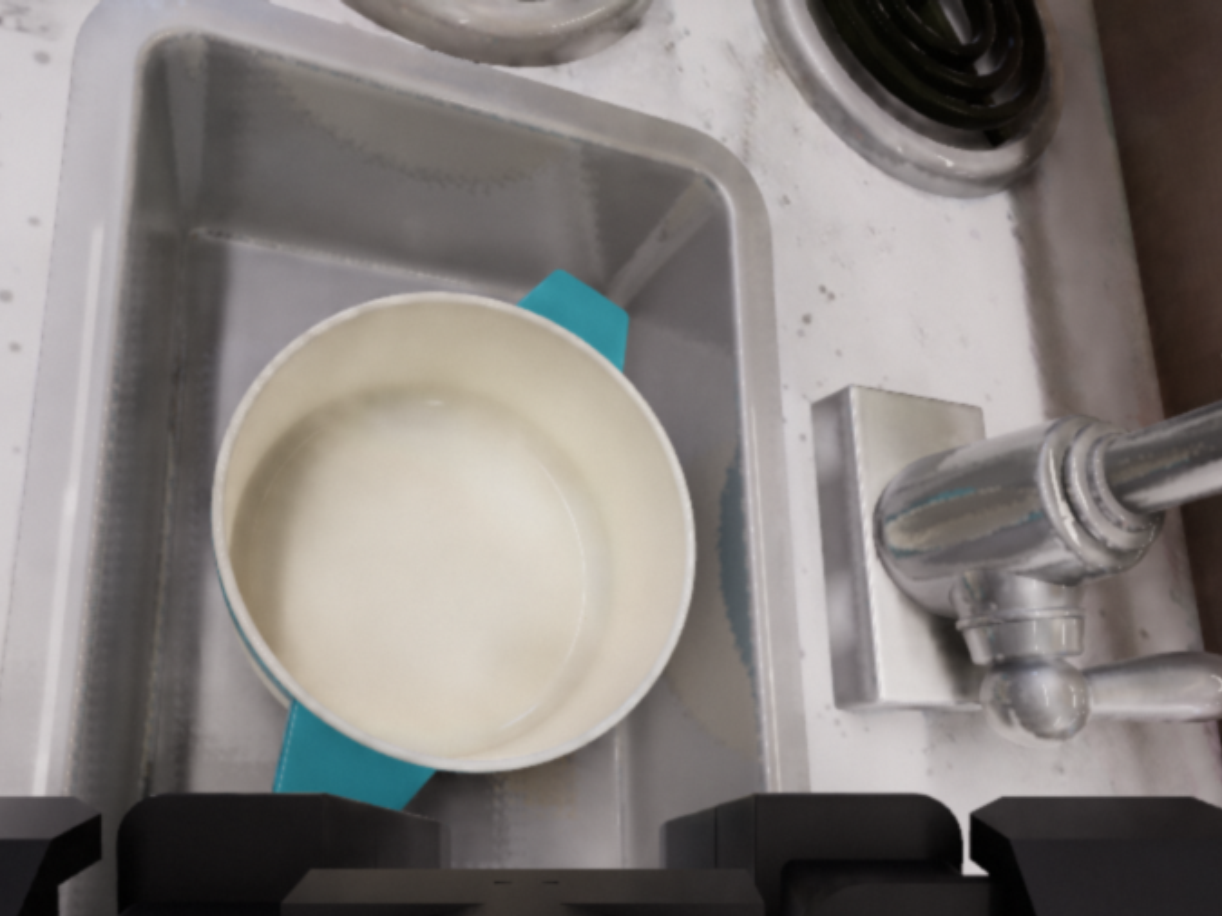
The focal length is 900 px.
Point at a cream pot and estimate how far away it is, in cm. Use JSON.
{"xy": [513, 453], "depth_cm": 29.5}
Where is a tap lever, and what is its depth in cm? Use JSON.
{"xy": [1181, 681], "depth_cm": 22.1}
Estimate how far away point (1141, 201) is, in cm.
34.7
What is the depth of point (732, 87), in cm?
28.1
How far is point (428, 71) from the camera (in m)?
0.236
